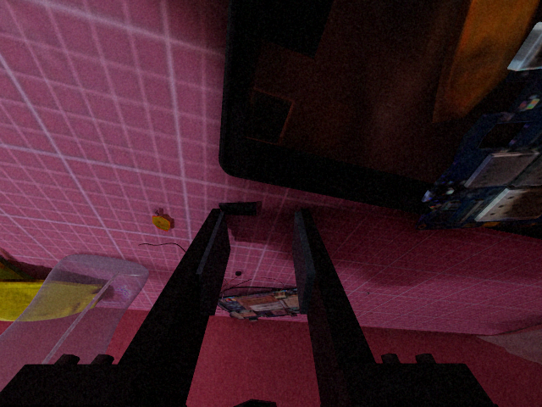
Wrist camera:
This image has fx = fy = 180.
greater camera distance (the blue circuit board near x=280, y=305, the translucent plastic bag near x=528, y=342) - The translucent plastic bag
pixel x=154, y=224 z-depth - 4 inches
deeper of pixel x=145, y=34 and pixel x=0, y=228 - Pixel x=0, y=228
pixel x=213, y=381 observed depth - 8 inches
